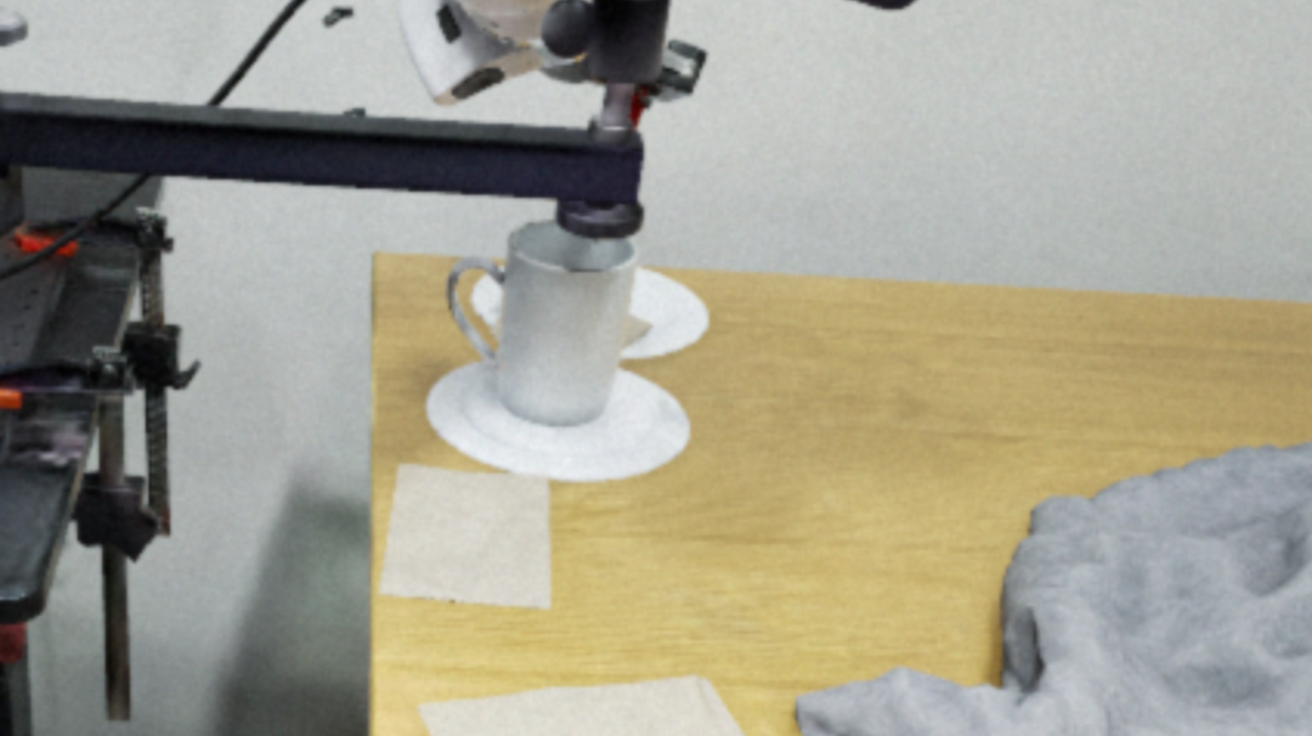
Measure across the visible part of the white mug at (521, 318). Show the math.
Physical size ≈ 12.3 cm
Edges: (449, 305), (624, 337)
Size in pixels = √((624 − 449)² + (337 − 305)²) = 178 px
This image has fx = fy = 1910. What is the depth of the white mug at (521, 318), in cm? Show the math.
Depth = focal length × physical size ÷ size in pixels = 1910 × 12.3 ÷ 178 = 132.0 cm
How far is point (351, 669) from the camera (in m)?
2.05
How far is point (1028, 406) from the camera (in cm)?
143.3
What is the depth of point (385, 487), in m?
1.28
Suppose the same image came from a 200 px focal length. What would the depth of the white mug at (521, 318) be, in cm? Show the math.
Depth = focal length × physical size ÷ size in pixels = 200 × 12.3 ÷ 178 = 13.8 cm
